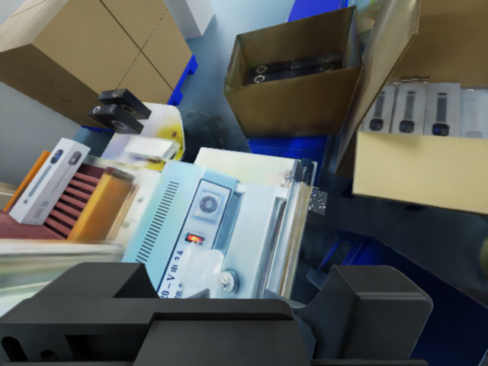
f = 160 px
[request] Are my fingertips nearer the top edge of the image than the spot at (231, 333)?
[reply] Yes.
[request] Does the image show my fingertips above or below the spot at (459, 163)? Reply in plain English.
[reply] The fingertips appear below the spot at (459, 163) in the image.
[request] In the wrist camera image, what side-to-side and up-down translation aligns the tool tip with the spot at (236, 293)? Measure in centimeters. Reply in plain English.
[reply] It needs 0.3 cm left and 9.4 cm down.
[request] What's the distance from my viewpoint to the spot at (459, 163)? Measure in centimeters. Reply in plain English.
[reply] About 27.1 cm from the camera.
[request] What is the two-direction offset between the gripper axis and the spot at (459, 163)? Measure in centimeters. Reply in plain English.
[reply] Shift 36.8 cm right and 8.4 cm up.
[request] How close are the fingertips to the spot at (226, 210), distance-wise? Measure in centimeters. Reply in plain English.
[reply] 18.1 cm, roughly.
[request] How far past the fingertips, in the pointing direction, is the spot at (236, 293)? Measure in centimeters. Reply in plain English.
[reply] Roughly 7.7 cm.
